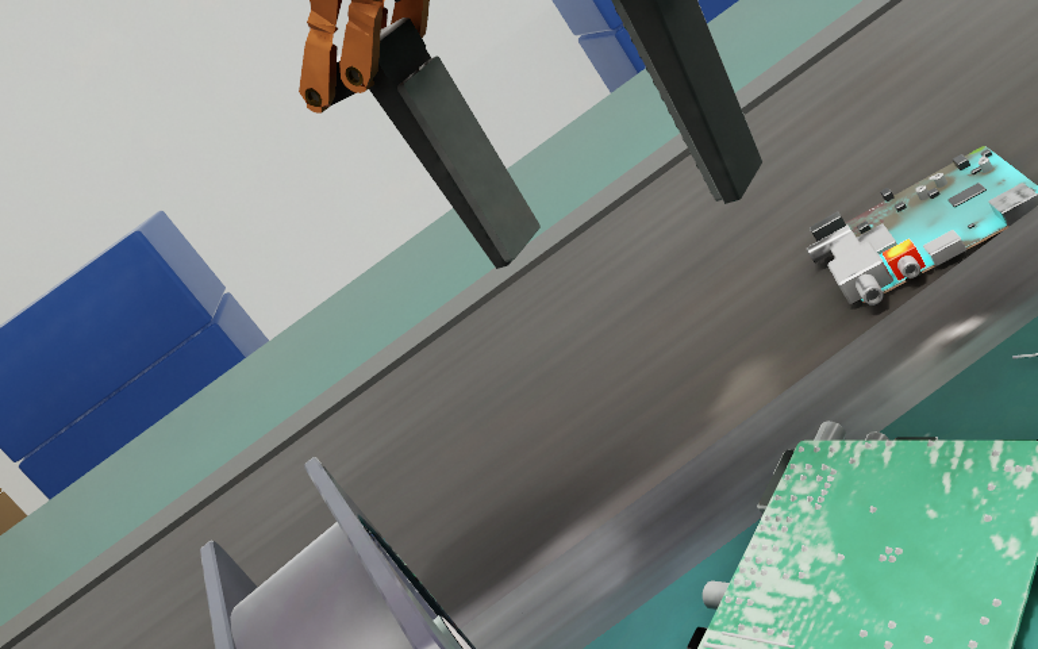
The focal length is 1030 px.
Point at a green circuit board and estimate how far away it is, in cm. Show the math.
Position in the image: (962, 203)
Edge pixels: (831, 272), (1012, 167)
Apparent size = √((1012 - 831)² + (272 - 167)²) = 209 px
True size ≈ 10.2 cm
Depth = focal length · true size / apparent size = 1030 · 10.2 / 209 = 50.3 cm
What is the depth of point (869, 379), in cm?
40.0
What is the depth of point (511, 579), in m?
0.450
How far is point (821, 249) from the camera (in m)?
0.515
